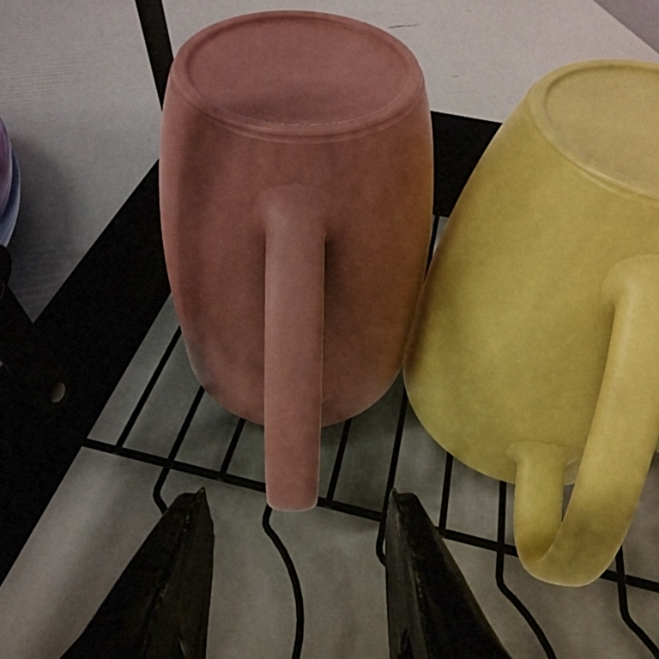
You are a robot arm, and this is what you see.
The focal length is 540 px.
How wide is the pink mug at column 323, row 125, for grasping purposes?

7.0 cm.

